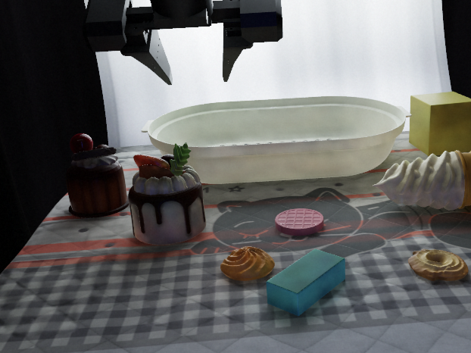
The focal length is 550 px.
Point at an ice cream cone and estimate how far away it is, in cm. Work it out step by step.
Pixel: (403, 182)
Opposite edges: (452, 151), (454, 209)
Size in the image = sqrt((454 - 452)**2 + (209 - 151)**2) = 58 px
Physical size ~ 5.4 cm
Distance = focal length * physical size / size in the image = 550 * 5.4 / 58 = 51.2 cm
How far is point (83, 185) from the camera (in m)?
0.538
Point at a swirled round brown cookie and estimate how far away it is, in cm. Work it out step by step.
Pixel: (241, 266)
Opposite edges: (221, 271), (270, 256)
Size in the image = sqrt((270 - 221)**2 + (271 - 256)**2) = 51 px
Physical size ~ 4.0 cm
Distance = focal length * physical size / size in the image = 550 * 4.0 / 51 = 43.1 cm
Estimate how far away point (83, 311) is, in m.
0.395
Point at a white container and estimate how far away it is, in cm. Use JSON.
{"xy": [238, 133], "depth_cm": 76.9}
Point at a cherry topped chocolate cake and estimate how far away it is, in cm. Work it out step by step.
Pixel: (95, 179)
Opposite edges: (91, 138), (100, 217)
Size in the image = sqrt((100 - 91)**2 + (217 - 138)**2) = 80 px
Physical size ~ 7.9 cm
Distance = focal length * physical size / size in the image = 550 * 7.9 / 80 = 54.3 cm
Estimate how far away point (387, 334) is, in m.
0.353
